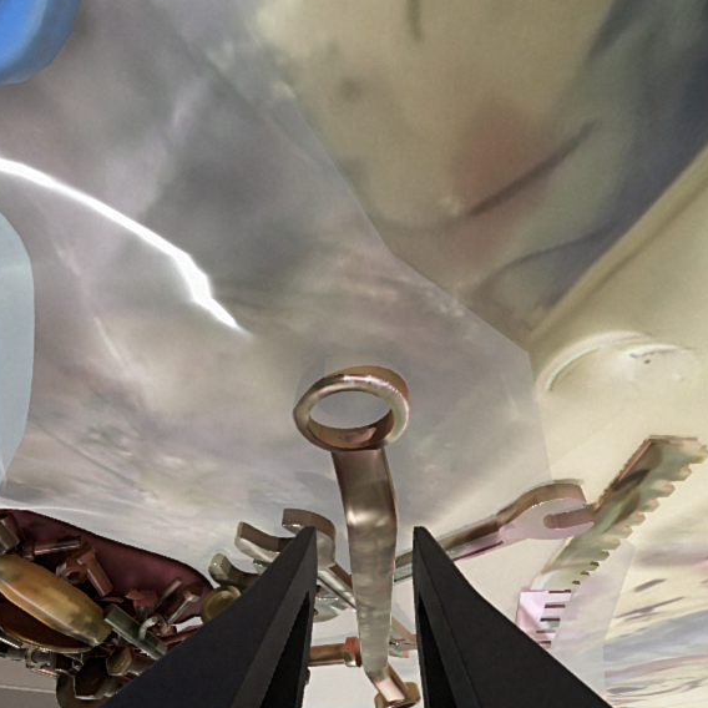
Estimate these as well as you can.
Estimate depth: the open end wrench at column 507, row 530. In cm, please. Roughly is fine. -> 16 centimetres
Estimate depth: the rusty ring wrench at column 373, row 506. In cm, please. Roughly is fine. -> 12 centimetres
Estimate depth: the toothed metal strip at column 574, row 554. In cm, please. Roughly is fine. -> 18 centimetres
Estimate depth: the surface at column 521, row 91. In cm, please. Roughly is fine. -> 7 centimetres
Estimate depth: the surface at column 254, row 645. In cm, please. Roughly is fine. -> 6 centimetres
